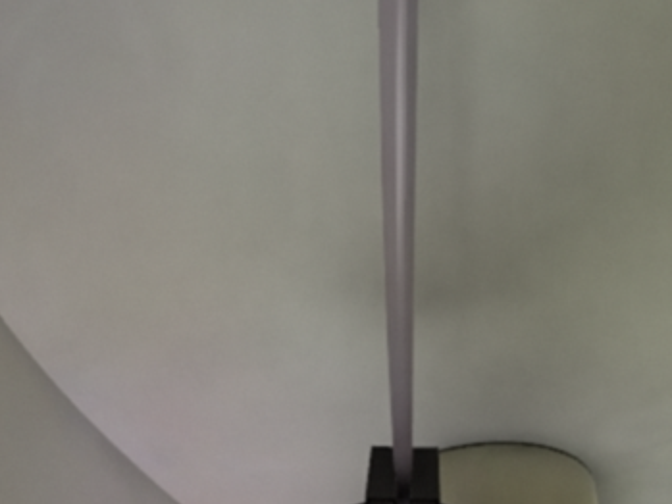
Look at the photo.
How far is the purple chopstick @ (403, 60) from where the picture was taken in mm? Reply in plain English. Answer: Close to 72 mm.
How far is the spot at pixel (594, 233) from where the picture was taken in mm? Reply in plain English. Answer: Close to 169 mm.
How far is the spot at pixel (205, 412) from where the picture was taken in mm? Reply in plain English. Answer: Close to 270 mm.
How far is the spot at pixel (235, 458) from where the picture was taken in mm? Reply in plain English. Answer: Close to 290 mm.
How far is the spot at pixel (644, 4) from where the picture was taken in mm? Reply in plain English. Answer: Close to 122 mm.
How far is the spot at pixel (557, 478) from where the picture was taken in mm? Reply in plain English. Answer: Close to 215 mm.
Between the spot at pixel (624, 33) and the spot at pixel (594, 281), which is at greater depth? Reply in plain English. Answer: Probably the spot at pixel (594, 281).
